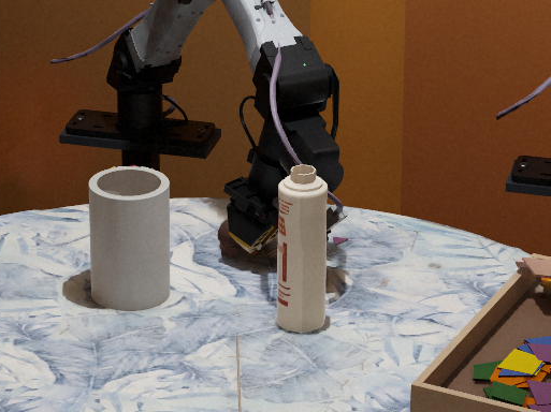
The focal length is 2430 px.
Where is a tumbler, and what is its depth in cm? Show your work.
Position in the image: (128, 199)
Opposite edges: (129, 165), (130, 311)
Span in pixels = sqrt((130 - 129)^2 + (311 - 165)^2) = 146 px
Actual span ≈ 17.7 cm
Distance = focal length * actual span / span in pixels = 2430 * 17.7 / 146 = 294.6 cm
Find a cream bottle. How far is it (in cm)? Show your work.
Position in the image: (300, 247)
Opposite edges: (300, 332), (303, 165)
Span in pixels = sqrt((303 - 300)^2 + (332 - 165)^2) = 167 px
Actual span ≈ 20.0 cm
Distance = focal length * actual span / span in pixels = 2430 * 20.0 / 167 = 291.0 cm
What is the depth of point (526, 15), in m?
3.494
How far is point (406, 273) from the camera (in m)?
3.010
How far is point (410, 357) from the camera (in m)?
2.813
